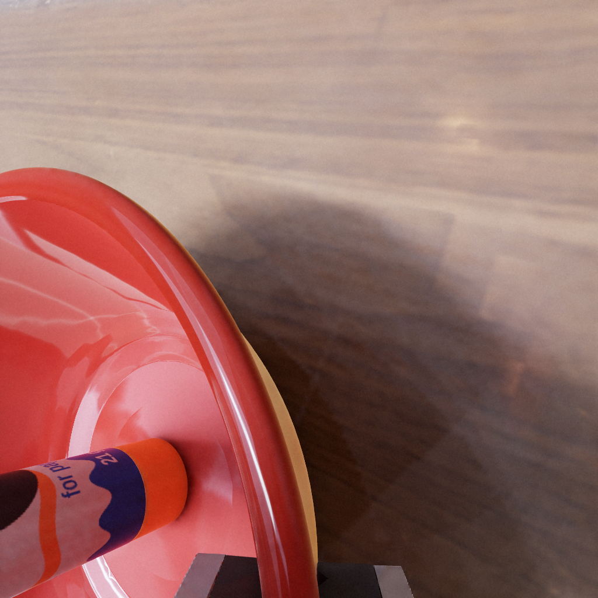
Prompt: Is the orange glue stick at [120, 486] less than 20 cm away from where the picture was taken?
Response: Yes.

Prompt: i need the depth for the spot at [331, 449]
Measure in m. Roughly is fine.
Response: The depth is 0.13 m.

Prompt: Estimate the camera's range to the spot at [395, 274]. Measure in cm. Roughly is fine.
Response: Looks like 13 cm.

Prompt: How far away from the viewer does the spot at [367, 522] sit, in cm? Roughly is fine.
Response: 12 cm or so.

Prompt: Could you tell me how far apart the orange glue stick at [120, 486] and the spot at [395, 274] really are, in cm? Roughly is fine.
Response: About 9 cm, straight-line.

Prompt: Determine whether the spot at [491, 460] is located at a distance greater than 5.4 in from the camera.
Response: No.

